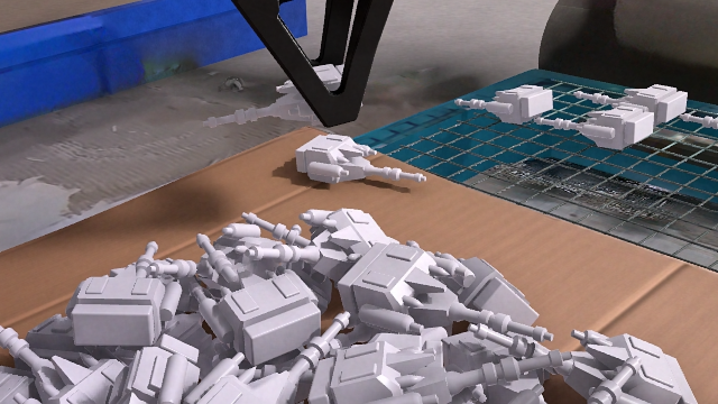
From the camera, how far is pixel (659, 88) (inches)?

18.9in

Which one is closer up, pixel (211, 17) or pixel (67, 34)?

pixel (67, 34)

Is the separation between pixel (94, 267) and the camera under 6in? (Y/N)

N

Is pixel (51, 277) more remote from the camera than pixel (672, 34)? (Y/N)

N

